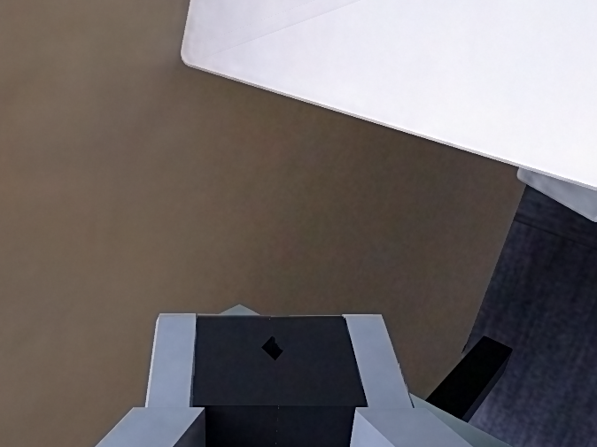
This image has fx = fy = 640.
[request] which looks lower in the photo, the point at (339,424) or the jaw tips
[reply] In the photo, the point at (339,424) appears lower than the jaw tips.
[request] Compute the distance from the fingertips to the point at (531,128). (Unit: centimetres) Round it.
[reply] Looks like 8 centimetres.
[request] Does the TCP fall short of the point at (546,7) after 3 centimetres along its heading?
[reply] yes
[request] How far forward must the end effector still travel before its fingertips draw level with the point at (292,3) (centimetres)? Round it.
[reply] 9 centimetres.
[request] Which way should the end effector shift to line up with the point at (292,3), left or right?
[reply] For the point at (292,3), it's right.
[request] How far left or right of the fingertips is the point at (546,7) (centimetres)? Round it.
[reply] Roughly 6 centimetres right.
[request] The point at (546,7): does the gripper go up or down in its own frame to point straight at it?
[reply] It's up in the gripper's frame.
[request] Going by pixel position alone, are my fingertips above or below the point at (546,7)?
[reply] The fingertips appear below the point at (546,7) in the image.
